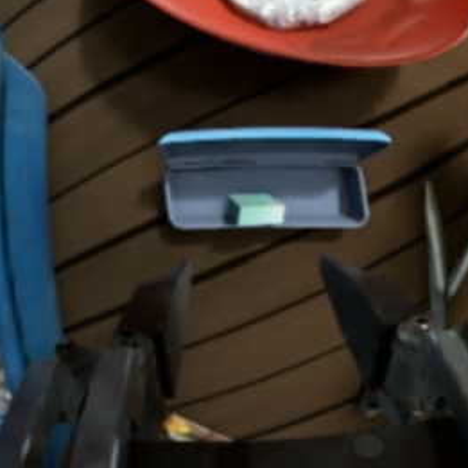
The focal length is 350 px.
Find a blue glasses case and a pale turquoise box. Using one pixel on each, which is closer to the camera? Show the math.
Blue glasses case: at (316, 196), depth ≈ 27.6 cm
Pale turquoise box: at (246, 212), depth ≈ 23.5 cm
Depths: 23.5 < 27.6
Answer: pale turquoise box
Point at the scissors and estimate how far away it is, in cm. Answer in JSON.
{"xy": [436, 241], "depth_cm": 28.3}
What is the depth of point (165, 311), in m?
0.084
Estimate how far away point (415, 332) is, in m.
0.067
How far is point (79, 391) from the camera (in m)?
0.061
